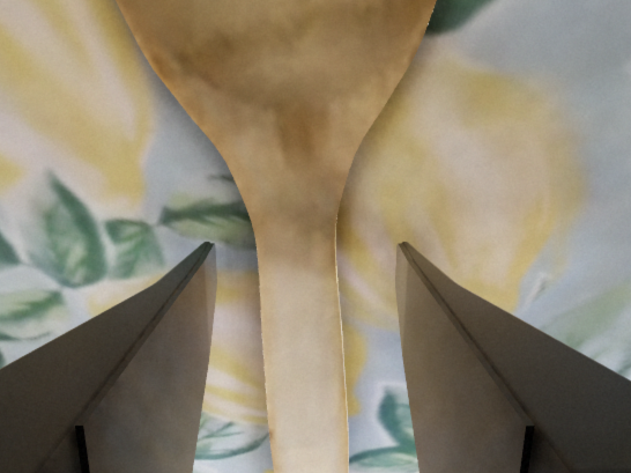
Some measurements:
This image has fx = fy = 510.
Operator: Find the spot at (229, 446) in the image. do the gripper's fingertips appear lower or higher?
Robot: higher
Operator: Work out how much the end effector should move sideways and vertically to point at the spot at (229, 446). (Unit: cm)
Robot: left by 2.9cm, down by 8.7cm
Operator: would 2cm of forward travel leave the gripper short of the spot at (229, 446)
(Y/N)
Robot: Y
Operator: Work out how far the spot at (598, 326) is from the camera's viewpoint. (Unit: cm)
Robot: 14.7cm
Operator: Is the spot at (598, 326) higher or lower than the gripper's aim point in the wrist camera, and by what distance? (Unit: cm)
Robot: down by 2.4cm
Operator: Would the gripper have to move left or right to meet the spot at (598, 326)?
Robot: right
